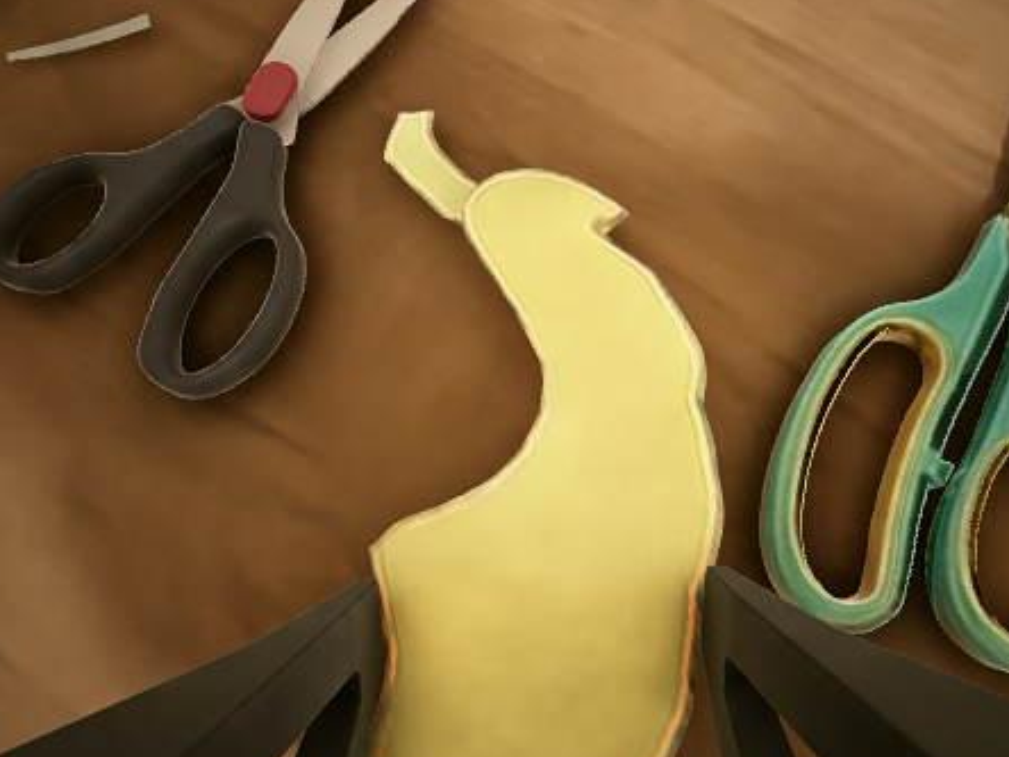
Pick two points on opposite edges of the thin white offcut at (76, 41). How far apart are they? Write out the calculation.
True size ≈ 3.6 cm
Endpoints: (9, 61), (149, 21)
Size in the image = √((149 − 9)² + (61 − 21)²) = 146 px
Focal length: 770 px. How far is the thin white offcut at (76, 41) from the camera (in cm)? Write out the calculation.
Distance from the camera = focal length × true size ÷ size in the image = 770 × 3.6 ÷ 146 = 19.0 cm
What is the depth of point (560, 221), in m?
0.14
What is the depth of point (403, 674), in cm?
12.1
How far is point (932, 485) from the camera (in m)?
0.16
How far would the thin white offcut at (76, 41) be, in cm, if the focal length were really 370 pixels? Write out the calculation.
Distance from the camera = focal length × true size ÷ size in the image = 370 × 3.6 ÷ 146 = 9.1 cm
